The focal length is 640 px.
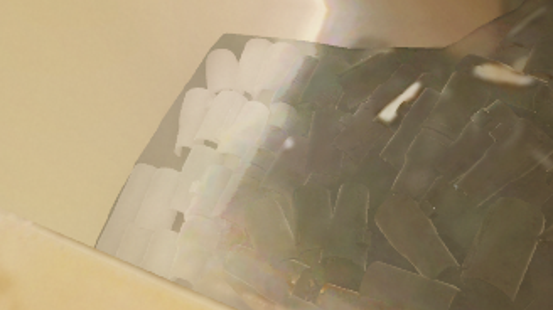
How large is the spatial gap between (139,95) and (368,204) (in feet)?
0.52

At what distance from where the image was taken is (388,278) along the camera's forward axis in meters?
0.32

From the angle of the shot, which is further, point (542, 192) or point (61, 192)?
point (61, 192)

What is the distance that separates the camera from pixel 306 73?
1.364 feet

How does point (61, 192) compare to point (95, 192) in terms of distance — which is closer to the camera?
point (61, 192)

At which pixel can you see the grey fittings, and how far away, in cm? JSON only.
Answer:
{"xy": [240, 88], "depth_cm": 42.7}

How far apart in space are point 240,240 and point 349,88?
0.11m

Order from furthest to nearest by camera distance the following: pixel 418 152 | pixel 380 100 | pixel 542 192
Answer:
pixel 380 100
pixel 418 152
pixel 542 192

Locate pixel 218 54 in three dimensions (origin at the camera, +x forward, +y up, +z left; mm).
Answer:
(449, 71, 42)

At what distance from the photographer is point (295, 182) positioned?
373 millimetres

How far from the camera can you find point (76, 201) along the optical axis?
0.37m

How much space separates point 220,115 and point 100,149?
0.262 feet

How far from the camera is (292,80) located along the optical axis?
0.41 m

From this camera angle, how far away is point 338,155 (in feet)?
1.25

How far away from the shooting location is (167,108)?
1.416 feet

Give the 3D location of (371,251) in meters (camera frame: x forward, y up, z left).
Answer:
(0.343, -0.049, -0.048)

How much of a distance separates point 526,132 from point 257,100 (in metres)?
0.17

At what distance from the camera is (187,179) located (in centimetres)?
38.8
